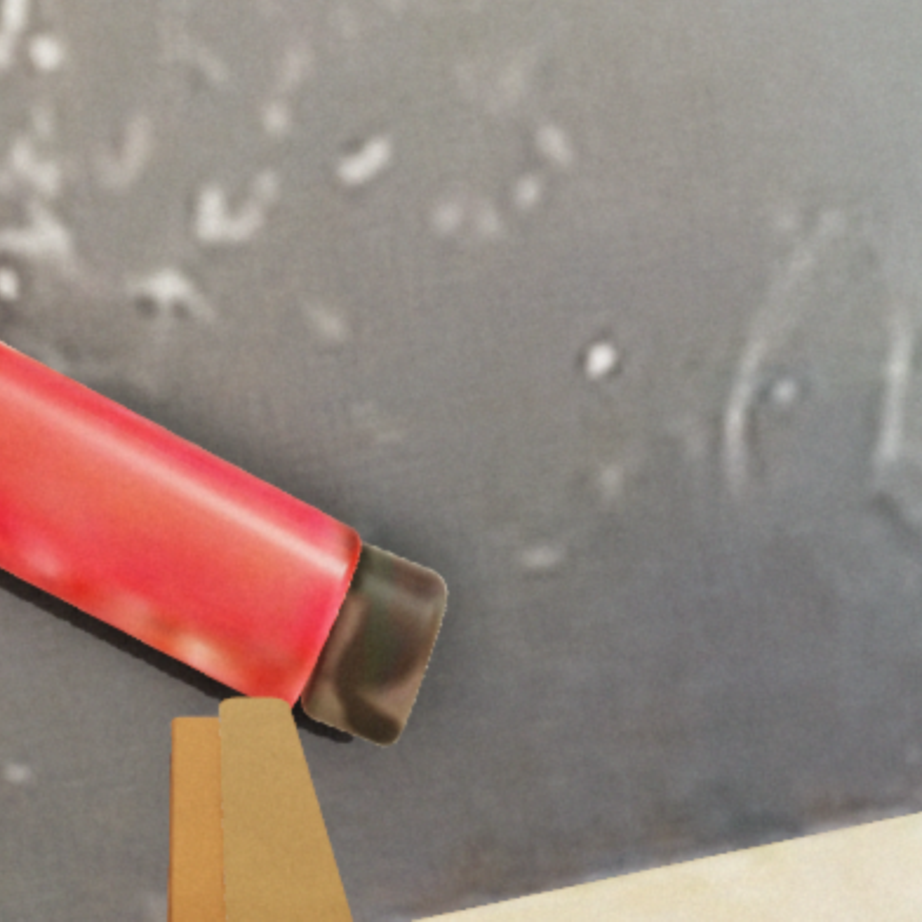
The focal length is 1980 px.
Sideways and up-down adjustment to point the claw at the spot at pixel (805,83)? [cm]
8.2 to the right, 2.9 up
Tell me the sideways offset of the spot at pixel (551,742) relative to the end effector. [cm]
5.6 to the right
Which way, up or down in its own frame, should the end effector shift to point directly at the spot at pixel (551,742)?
down
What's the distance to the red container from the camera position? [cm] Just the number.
23.2
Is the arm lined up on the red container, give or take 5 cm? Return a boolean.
true
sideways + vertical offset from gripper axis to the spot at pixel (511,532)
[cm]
5.0 to the right, 2.6 down
